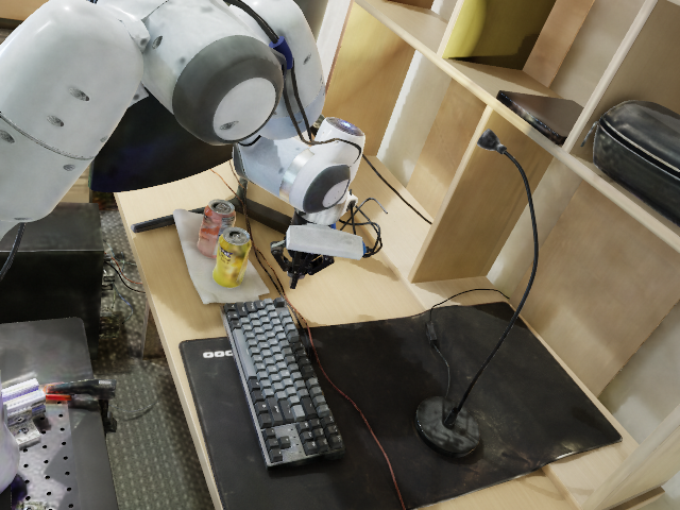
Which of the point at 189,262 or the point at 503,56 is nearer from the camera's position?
the point at 189,262

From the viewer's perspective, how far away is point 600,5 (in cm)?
121.9

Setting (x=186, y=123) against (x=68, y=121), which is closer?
(x=68, y=121)

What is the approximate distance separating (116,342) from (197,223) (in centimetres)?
91.1

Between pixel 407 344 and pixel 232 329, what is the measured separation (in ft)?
1.220

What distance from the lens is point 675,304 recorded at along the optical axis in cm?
108.7

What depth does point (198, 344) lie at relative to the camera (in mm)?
1056

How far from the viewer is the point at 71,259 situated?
64.08 inches

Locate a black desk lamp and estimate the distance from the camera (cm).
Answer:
(443, 418), 105.8 cm

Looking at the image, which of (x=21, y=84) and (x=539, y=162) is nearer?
(x=21, y=84)

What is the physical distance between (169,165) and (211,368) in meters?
0.437

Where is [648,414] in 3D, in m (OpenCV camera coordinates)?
(0.626, 0.324, 1.179)

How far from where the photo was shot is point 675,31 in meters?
0.895

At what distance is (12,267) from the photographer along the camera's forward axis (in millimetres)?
1573

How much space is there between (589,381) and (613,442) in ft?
0.484

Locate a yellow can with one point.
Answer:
[234,255]

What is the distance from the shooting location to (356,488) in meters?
0.918

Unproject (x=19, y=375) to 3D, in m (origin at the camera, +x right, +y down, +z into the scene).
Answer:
(-0.517, 0.195, 0.938)

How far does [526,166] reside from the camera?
4.187 feet
